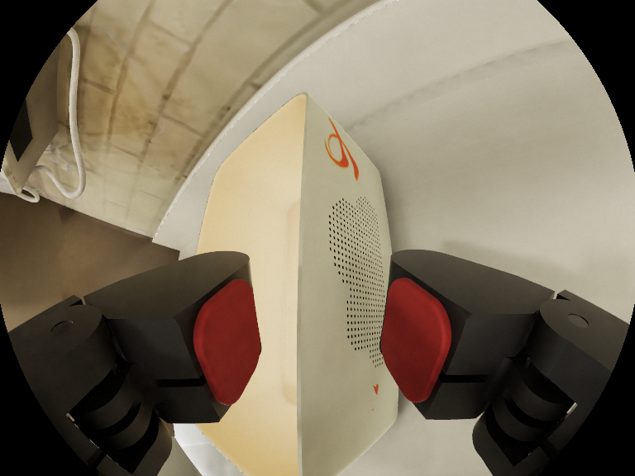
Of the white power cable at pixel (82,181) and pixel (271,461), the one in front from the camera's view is pixel (271,461).
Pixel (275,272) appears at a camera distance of 216 mm.
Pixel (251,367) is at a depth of 62 mm.
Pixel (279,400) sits 168 mm from the camera.
